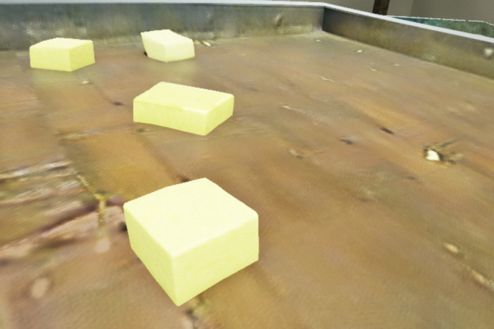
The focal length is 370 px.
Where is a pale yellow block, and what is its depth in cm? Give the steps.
Position in the image: (191, 225)
Edges: (141, 260), (241, 202)
Apparent size = √((241 − 141)² + (260 − 202)²) = 116 px
Actual size ≈ 4.0 cm
Depth = focal length × actual size / apparent size = 370 × 4.0 / 116 = 12.8 cm
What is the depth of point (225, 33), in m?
0.461
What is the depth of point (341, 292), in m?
0.127
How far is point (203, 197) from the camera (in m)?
0.134
